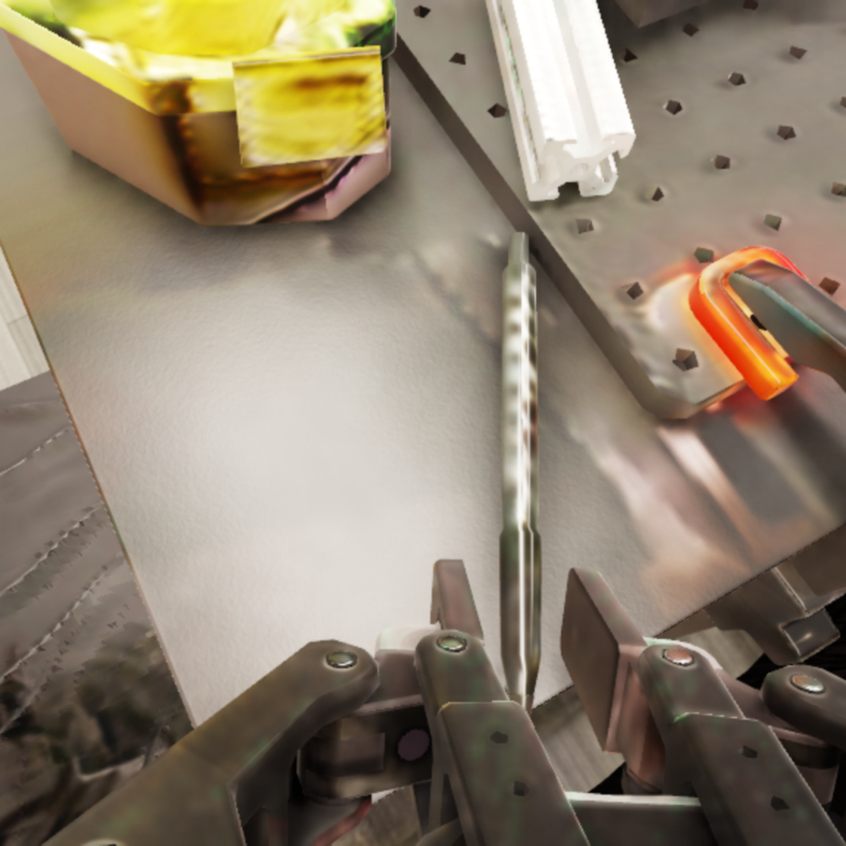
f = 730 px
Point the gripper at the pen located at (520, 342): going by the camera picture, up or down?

up

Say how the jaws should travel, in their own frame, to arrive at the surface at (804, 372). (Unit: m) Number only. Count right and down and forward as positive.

(0.095, -0.044, 0.061)

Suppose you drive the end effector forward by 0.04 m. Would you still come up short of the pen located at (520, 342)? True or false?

True.

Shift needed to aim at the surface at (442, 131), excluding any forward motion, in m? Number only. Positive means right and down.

(-0.010, -0.120)

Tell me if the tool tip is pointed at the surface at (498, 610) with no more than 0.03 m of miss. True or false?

True.

